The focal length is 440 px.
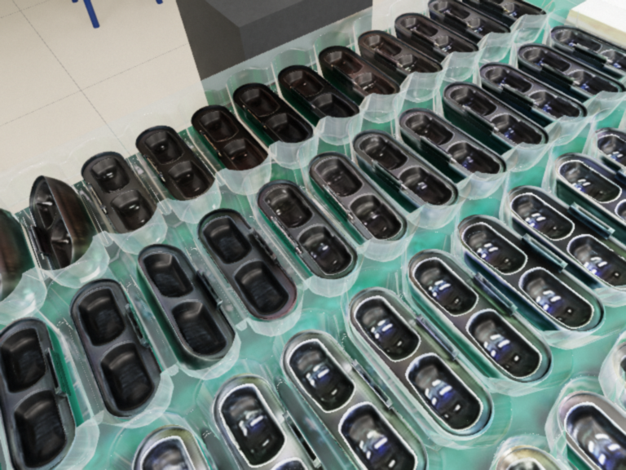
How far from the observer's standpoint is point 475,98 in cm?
25.3

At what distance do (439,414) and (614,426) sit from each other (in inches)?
2.24

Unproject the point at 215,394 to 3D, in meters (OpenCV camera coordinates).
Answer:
(-0.036, 0.058, 0.160)

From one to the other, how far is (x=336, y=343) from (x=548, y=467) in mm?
80

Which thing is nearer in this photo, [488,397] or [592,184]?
[488,397]

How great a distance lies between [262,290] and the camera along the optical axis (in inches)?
7.54

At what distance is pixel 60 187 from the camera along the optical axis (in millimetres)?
222

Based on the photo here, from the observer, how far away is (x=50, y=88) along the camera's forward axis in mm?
1633

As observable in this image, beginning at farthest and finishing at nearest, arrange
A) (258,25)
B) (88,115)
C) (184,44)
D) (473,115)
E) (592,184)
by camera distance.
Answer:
(184,44)
(88,115)
(258,25)
(473,115)
(592,184)

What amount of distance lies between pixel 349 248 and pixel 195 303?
0.07 meters

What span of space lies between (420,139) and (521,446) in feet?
0.49

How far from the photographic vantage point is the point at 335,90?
10.25 inches

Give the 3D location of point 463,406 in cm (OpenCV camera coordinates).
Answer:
(5.4, 6.2, 15.8)

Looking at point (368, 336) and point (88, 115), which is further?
point (88, 115)

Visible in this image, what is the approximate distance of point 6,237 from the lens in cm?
20.6

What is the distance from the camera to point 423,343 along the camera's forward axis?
168 mm

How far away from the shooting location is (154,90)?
5.188 feet
